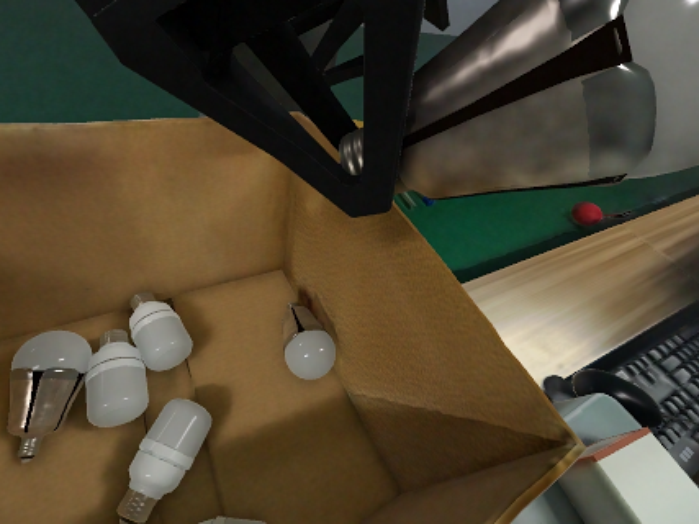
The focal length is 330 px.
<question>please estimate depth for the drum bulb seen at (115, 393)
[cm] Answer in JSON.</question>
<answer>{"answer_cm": 27.4}</answer>
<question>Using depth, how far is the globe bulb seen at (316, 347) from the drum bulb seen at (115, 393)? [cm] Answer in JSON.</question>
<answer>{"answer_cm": 19.0}</answer>
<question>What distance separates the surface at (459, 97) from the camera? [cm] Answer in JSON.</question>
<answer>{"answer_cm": 8.0}</answer>
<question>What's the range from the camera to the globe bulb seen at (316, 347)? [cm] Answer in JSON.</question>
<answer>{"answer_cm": 34.7}</answer>
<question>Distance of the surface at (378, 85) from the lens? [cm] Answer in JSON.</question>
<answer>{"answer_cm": 6.9}</answer>
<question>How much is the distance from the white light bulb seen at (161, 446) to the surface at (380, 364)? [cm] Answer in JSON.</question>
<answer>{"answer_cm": 20.0}</answer>
